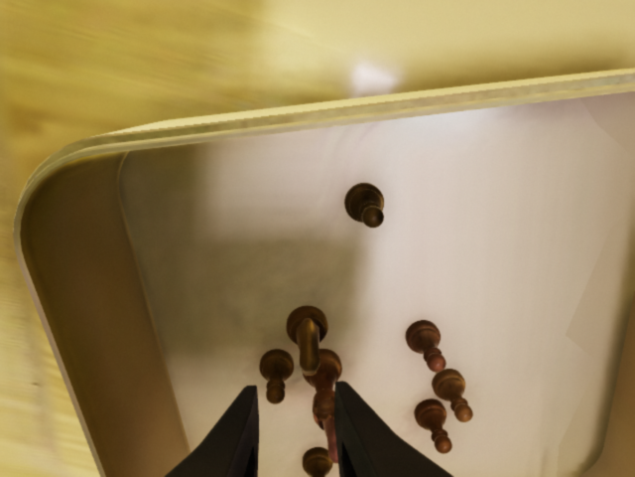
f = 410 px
Prompt: would 5.5 cm of forward travel leave the gripper short of the dark knight located at 315,329
Response: no

Prompt: Relative to the gripper, how far over to the left or right is the dark pawn located at 359,195? (Unit: cm) No need to be exact.
Response: right 2 cm

Prompt: Say the move that gets the fingers lined up with the spot at pixel 114,155. (Unit: cm) No need to be exact.
Response: left 5 cm, up 6 cm

Prompt: Is the gripper pointing at the dark knight located at 315,329 tightly enough, meaning within 2 cm?
Response: yes

Prompt: For the fingers to point straight at the spot at pixel 616,412, how much horizontal and vertical travel is needed? (Unit: cm) No need to be exact.
Response: right 14 cm, down 5 cm

Prompt: how should u move the fingers to reach the spot at pixel 565,225 (side, height, depth)
(Unit: cm) No need to be exact.
Response: right 10 cm, up 3 cm, forward 4 cm

Prompt: Would the gripper still be short of the spot at pixel 616,412 after advancing 10 cm in the direction it points?
Response: no

